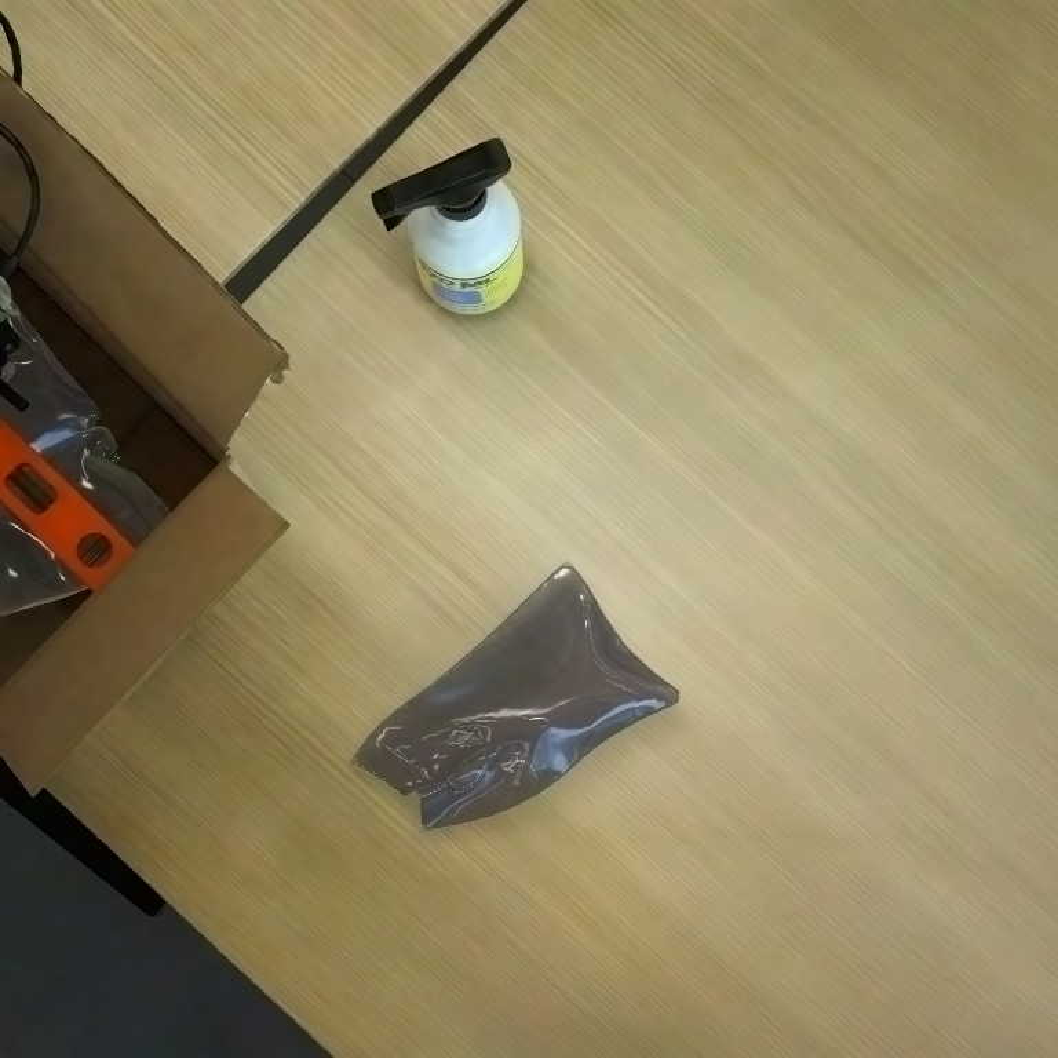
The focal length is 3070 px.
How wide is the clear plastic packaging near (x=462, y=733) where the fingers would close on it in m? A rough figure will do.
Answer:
Around 0.1 metres, I'd say.
